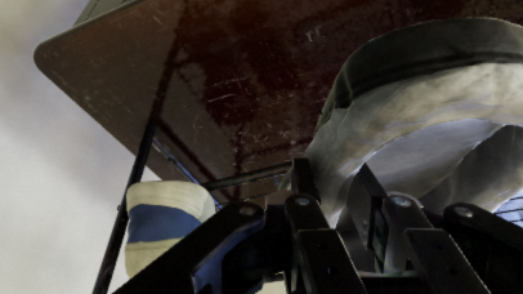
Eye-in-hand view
left shift needed to align gripper with the black metal shoe rack located at (141, 161)? -> yep
How far does the hand have to reach forward to get level with the black metal shoe rack located at (141, 161)? -> 343 mm
